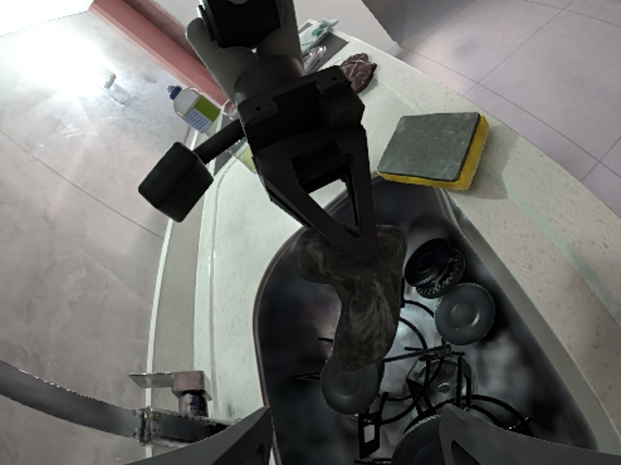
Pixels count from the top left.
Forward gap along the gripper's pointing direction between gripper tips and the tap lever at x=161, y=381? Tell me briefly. 18.8 cm.
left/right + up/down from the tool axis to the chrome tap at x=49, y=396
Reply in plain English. 25.8 cm to the left and 8.8 cm down in the end effector's frame.
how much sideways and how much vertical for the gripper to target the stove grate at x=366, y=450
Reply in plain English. 1.7 cm to the right and 17.7 cm down, then it's aligned.
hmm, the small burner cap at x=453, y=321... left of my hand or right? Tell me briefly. right
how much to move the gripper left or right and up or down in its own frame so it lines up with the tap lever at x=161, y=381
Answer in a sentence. The alignment correction needed for the tap lever at x=161, y=381 in the end effector's frame is 22.3 cm to the left and 14.0 cm down.
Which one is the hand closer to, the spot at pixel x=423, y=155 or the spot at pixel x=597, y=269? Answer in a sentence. I'd say the spot at pixel x=597, y=269.
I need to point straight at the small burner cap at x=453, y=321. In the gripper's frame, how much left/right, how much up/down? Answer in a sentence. In the gripper's own frame, pointing the fingers straight at the small burner cap at x=453, y=321 calls for a shift of 11.8 cm to the right and 6.4 cm down.
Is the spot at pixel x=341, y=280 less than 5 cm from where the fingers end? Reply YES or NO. NO
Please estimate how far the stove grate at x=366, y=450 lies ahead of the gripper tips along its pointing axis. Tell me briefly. 14.8 cm ahead.
